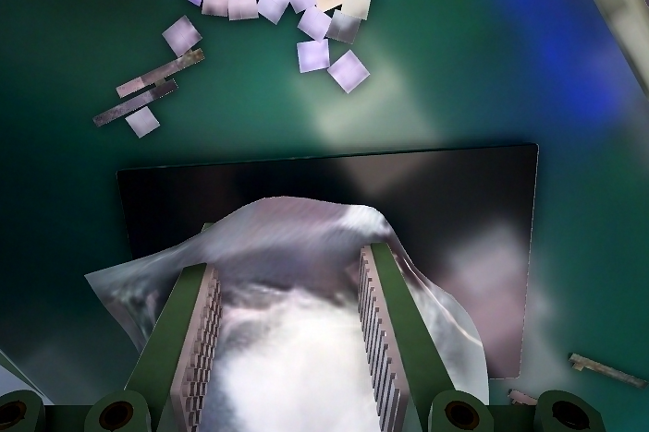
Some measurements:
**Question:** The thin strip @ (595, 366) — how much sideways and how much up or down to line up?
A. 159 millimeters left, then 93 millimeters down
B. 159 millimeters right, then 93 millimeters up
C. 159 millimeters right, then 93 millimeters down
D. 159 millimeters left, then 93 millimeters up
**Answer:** C

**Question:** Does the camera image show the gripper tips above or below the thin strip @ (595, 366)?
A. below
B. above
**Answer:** B

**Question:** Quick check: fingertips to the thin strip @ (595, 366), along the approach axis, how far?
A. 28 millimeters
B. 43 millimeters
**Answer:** A

